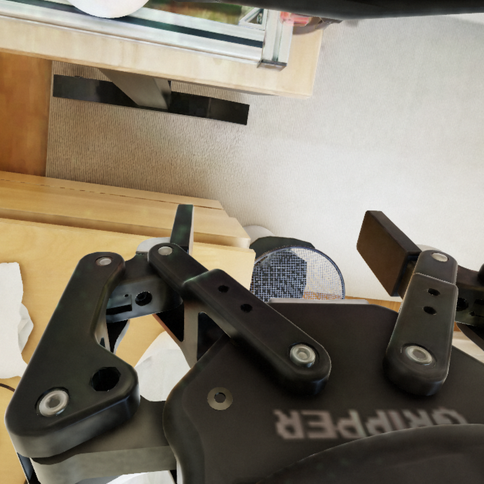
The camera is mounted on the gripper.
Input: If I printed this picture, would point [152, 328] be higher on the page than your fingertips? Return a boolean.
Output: false
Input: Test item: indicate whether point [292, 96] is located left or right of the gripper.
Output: right
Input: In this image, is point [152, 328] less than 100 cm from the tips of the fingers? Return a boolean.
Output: true
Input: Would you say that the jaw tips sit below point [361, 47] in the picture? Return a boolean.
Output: true
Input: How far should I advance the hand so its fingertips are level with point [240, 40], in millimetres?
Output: about 384 mm
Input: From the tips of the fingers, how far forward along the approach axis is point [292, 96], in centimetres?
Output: about 43 cm
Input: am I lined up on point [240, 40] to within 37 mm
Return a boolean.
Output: false
